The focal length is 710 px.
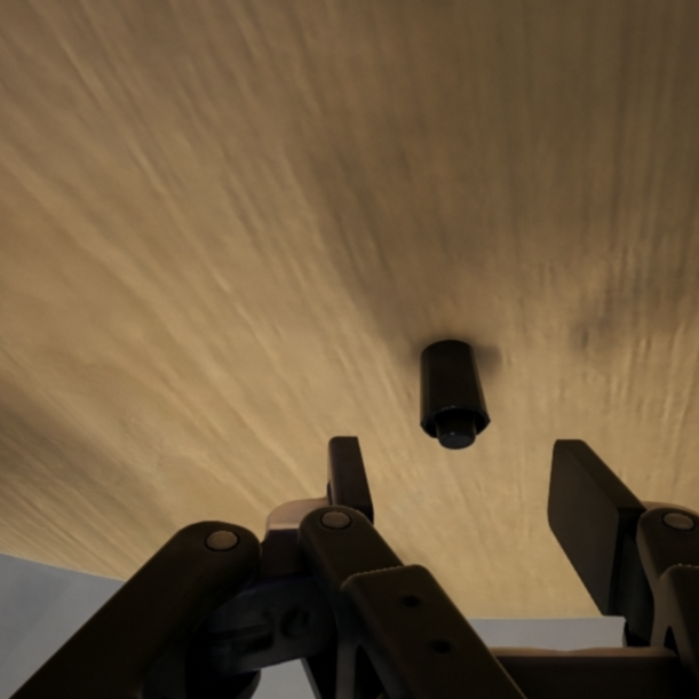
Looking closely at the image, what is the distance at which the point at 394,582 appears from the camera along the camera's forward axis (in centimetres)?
9.3

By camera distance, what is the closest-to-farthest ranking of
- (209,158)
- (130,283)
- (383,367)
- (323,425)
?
1. (209,158)
2. (130,283)
3. (383,367)
4. (323,425)

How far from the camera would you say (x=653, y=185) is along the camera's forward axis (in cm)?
15.5

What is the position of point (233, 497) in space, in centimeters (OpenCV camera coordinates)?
(-4.5, 5.7, 27.6)

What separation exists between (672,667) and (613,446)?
0.549 feet

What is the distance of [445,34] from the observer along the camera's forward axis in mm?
127

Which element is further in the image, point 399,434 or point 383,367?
point 399,434

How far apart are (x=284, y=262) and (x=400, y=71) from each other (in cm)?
5.7

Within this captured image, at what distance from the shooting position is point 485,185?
0.507ft

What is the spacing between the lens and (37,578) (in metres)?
0.665

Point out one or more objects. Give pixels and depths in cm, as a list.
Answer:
- black marker cap (443, 404): 18.4 cm

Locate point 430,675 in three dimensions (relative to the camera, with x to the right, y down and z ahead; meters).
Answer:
(0.009, 0.035, 0.076)

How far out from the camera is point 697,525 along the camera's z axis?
0.119 metres

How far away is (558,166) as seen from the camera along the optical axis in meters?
0.151

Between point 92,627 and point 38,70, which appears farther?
point 38,70

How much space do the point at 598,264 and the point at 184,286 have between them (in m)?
0.103

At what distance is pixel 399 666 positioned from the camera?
78 millimetres

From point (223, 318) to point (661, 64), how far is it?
0.117m
